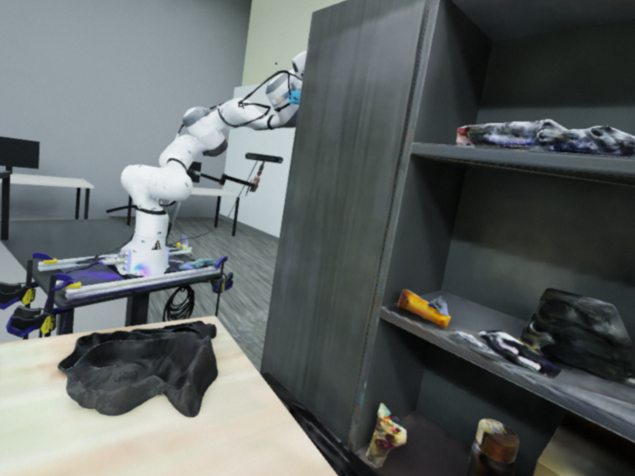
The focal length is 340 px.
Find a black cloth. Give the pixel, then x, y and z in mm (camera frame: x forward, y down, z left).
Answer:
(140, 373), at (597, 235, 314)

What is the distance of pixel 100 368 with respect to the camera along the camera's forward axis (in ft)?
1.871

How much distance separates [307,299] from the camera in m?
0.977

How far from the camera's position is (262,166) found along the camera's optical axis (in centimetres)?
152.5

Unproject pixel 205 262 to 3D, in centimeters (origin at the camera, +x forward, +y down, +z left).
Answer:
(138.9, 9.6, 46.9)

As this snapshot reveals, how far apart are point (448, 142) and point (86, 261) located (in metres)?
1.249

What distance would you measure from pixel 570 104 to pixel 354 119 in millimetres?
478

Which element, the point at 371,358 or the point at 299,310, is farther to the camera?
the point at 299,310

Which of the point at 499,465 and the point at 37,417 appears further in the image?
the point at 499,465

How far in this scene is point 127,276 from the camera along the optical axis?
1.161 m

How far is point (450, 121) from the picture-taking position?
0.819m

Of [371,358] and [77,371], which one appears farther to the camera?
[371,358]

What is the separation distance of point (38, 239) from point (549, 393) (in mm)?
1820

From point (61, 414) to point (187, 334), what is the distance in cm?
22.1

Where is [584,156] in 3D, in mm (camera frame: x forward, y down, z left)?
(534, -128, -405)

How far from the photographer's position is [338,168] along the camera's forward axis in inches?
34.65

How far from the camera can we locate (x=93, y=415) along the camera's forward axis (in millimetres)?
523

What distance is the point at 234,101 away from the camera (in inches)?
50.02
